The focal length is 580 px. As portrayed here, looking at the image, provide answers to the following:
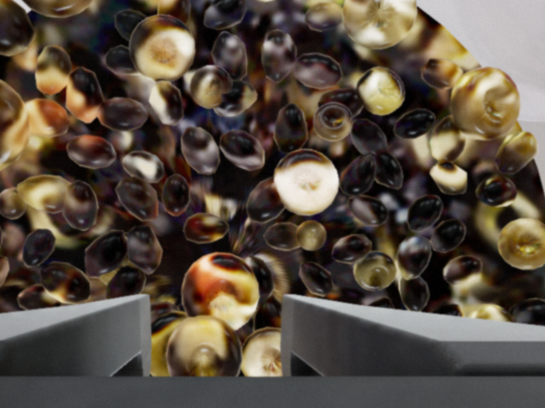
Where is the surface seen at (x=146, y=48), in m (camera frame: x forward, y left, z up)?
(0.137, 0.030, 0.037)

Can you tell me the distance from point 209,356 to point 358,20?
0.284 feet

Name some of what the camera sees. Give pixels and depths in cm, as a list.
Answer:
- olive slice (216, 293): 13.0 cm

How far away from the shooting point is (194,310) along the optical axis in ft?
0.416

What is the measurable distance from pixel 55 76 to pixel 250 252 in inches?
2.58

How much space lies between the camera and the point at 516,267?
155 millimetres

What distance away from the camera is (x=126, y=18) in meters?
0.139

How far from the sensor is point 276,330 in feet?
0.443

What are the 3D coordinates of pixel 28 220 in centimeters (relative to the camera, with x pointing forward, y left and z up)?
(14.5, 6.4, -0.4)

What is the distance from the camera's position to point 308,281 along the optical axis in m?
0.144

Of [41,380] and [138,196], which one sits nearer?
[41,380]

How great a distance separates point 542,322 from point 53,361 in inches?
4.85

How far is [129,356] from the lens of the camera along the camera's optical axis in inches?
3.60

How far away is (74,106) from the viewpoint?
5.26 inches

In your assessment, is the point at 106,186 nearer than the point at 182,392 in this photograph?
No

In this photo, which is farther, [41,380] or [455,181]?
[455,181]

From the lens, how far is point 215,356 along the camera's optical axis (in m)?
0.127

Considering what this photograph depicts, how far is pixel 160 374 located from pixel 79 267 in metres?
0.038
